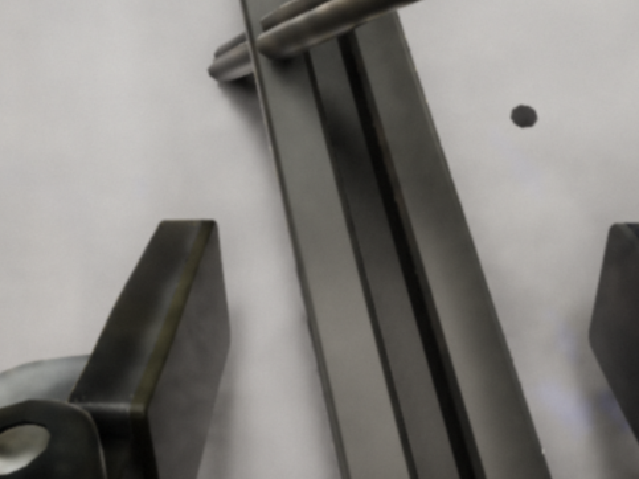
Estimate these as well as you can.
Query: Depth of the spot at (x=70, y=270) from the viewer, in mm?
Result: Roughly 118 millimeters from the viewpoint.
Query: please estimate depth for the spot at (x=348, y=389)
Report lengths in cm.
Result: Approximately 8.3 centimeters.
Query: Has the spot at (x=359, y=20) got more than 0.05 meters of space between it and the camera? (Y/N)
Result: Y
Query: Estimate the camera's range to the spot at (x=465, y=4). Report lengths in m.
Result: That's 0.138 meters.
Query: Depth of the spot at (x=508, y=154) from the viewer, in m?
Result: 0.124 meters from the camera.
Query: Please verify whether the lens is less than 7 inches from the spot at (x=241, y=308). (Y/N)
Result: Y
